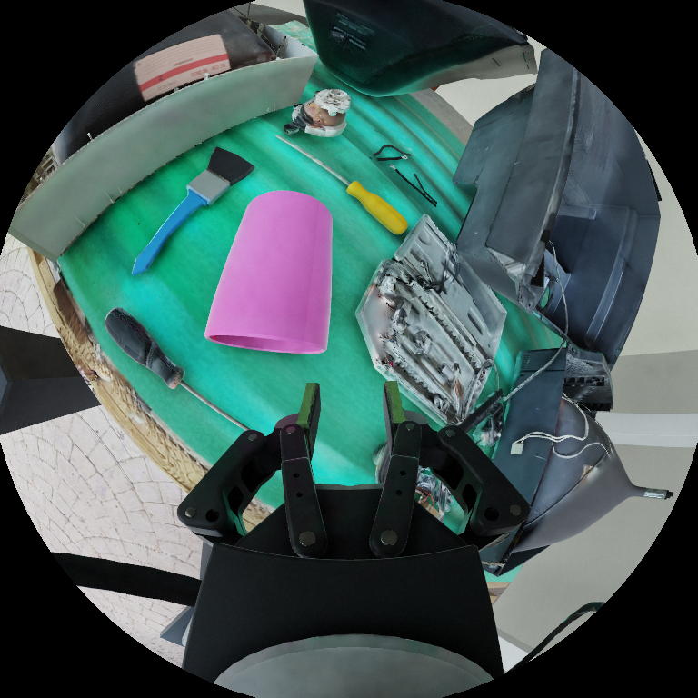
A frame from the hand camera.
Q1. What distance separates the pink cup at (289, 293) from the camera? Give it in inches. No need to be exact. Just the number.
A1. 7

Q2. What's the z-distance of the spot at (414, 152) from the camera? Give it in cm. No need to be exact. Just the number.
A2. 40

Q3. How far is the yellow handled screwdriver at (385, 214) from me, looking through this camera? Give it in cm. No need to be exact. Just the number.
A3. 31

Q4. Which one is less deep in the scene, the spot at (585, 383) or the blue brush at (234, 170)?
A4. blue brush at (234, 170)

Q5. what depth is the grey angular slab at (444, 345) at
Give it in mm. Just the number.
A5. 334

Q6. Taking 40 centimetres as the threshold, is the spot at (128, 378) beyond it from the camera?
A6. No

